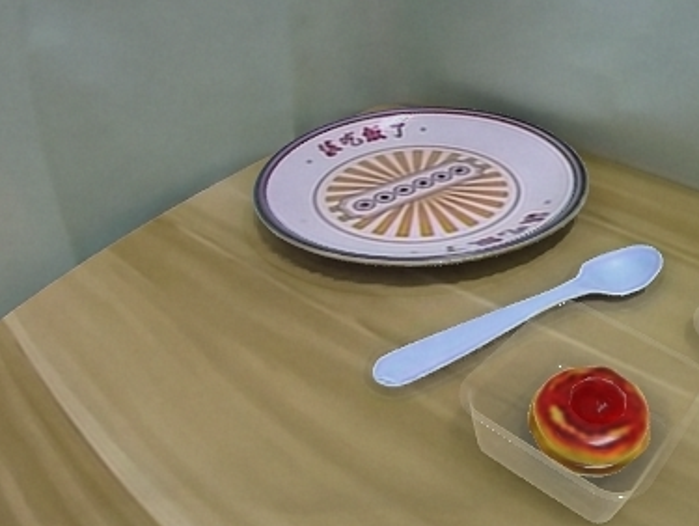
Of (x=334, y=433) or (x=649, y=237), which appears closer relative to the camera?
(x=334, y=433)

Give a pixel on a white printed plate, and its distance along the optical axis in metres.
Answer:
(474,198), 0.320 metres

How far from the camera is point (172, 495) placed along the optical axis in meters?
0.19

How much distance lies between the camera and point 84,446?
0.22 meters

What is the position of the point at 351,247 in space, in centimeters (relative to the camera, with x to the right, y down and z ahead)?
(0.1, -0.8, 28.3)

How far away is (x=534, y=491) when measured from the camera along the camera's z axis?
0.567 ft

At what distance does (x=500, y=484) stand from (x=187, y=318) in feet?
0.55

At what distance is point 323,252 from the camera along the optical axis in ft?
0.90

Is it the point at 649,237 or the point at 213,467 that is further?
the point at 649,237

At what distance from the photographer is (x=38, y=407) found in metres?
0.24

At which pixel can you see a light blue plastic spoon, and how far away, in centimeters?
(647, 260), 25.5 centimeters

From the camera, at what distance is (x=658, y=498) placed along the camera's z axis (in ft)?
0.53

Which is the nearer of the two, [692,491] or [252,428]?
[692,491]

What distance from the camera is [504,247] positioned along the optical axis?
0.852ft

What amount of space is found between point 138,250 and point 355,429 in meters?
0.19

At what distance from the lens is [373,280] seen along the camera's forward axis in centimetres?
27.6

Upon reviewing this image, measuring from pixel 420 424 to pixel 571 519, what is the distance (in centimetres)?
6.6

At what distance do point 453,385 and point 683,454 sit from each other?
9.3cm

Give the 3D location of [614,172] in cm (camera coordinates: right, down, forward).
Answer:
(16.9, -6.3, 34.0)
